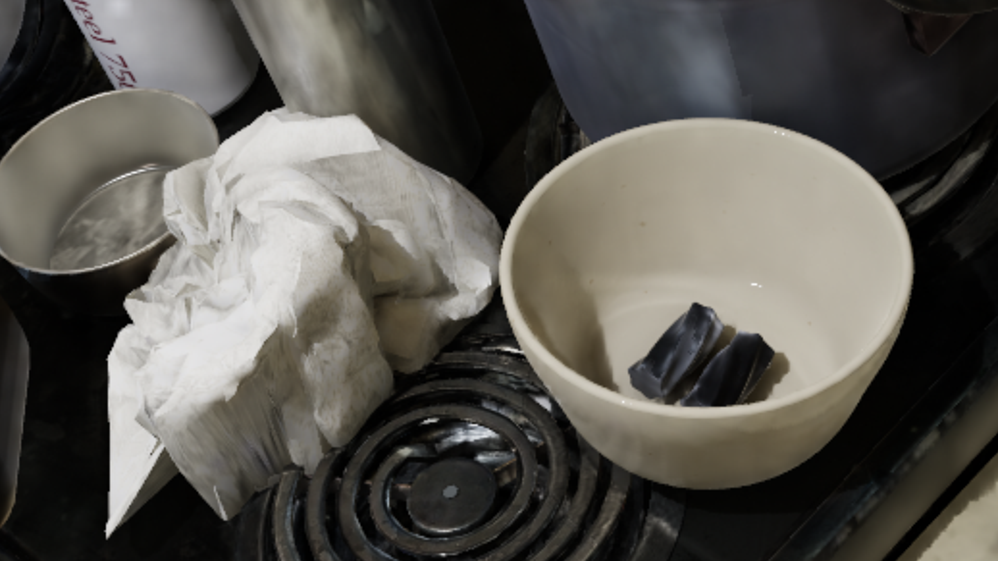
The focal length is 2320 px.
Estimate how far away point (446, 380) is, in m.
0.958
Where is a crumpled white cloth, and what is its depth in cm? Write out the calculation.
Location: (307, 286)
Edges: (109, 453), (410, 158)
Apparent size = √((410 - 109)² + (453 - 158)²) = 421 px
Actual size ≈ 17.5 cm
Depth = focal length · actual size / apparent size = 2320 · 17.5 / 421 = 96.4 cm
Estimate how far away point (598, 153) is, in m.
0.911
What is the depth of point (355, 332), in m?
0.920
